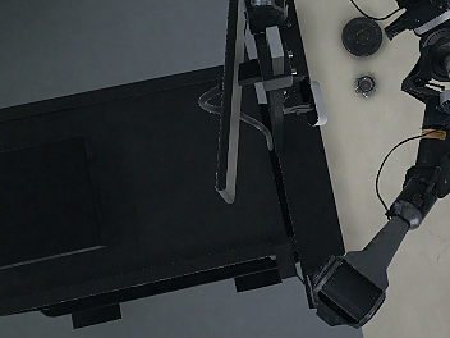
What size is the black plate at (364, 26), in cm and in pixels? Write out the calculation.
True span: about 9.1 cm
Opposite edges: (347, 22), (376, 51)
Span in pixels = sqrt((376 - 347)^2 + (51 - 22)^2) = 41 px
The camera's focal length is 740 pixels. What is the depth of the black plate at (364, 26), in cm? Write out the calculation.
Depth = focal length * true span / span in pixels = 740 * 9.1 / 41 = 164.2 cm
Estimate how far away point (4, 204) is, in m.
1.492
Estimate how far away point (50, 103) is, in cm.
159.5
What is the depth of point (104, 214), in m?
1.569
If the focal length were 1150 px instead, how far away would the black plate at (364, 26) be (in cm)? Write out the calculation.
Depth = focal length * true span / span in pixels = 1150 * 9.1 / 41 = 255.2 cm
